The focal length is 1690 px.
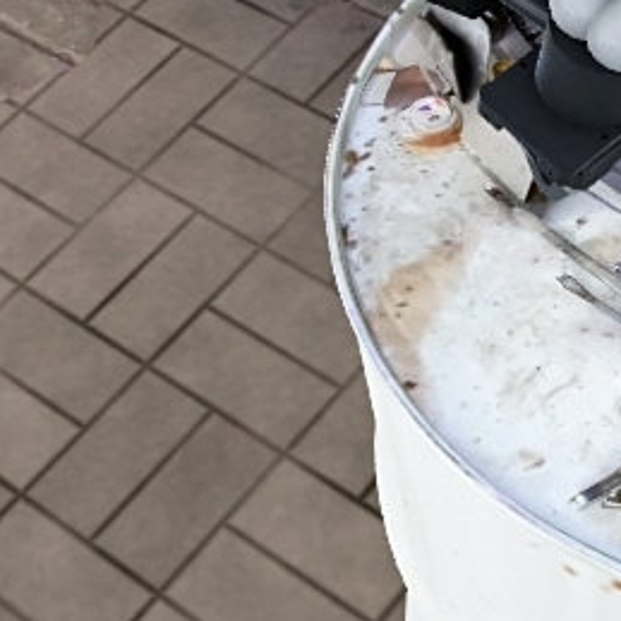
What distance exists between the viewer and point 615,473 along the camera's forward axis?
88.2cm

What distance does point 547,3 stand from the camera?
839mm

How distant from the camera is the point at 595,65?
31.38 inches

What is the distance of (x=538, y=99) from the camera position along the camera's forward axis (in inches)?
33.14

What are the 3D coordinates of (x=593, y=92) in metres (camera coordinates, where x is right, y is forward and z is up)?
(0.137, 0.809, 0.105)

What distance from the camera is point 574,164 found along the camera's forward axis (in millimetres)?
825

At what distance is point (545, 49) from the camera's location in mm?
819

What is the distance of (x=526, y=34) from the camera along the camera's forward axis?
3.511 ft

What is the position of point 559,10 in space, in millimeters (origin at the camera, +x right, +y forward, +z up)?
(118, 796, 142)

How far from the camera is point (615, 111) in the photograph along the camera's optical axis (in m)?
0.825

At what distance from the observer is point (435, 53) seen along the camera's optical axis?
1.066m
